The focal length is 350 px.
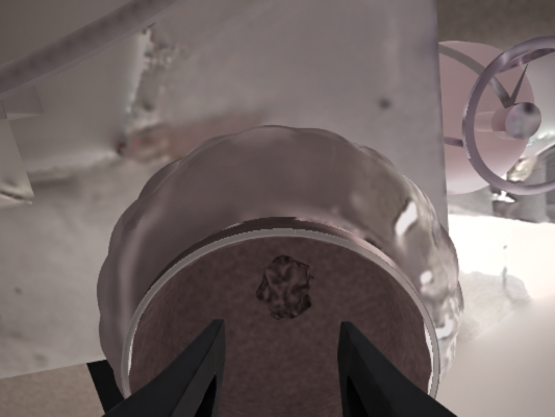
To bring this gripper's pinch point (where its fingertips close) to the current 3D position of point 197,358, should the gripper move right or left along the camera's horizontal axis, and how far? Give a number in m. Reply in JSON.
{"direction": "left", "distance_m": 0.019}

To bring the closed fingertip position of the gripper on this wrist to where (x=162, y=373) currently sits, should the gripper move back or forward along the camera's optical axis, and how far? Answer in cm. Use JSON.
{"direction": "back", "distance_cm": 3.5}

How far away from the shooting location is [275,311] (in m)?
0.134

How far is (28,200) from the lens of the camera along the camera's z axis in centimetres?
22.1

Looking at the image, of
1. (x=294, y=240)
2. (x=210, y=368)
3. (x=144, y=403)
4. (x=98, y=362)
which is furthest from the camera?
(x=98, y=362)

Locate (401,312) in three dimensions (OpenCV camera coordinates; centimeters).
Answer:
(4.8, 4.0, 13.3)

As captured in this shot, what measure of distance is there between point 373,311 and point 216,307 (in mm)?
66

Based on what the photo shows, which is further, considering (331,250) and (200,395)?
(331,250)

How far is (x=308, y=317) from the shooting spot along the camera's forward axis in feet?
0.485

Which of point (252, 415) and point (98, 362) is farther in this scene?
point (98, 362)

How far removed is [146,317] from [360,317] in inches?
3.38

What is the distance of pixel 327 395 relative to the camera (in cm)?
15.7

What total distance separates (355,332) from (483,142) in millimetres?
635

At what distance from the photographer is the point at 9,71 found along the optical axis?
0.154 metres

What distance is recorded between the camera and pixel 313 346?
151mm

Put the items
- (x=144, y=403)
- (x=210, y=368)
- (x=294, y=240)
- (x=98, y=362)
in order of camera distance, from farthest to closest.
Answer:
(x=98, y=362) > (x=294, y=240) > (x=210, y=368) > (x=144, y=403)

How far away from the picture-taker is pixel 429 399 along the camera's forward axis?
2.48 inches

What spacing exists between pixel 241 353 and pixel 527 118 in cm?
53.0

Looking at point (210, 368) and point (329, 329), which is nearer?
point (210, 368)

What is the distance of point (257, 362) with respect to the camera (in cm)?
15.3

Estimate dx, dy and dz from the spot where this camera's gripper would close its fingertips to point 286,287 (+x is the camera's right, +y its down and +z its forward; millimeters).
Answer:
(2, -9, 26)

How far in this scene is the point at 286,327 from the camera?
0.149 metres

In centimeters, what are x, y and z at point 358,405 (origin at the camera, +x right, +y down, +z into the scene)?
(2.1, 5.1, 9.0)

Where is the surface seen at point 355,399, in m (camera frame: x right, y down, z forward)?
(0.021, 0.050, 0.091)

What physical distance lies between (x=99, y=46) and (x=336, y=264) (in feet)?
0.472

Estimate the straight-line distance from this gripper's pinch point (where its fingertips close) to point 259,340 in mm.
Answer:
49

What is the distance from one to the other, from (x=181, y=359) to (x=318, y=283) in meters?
0.077
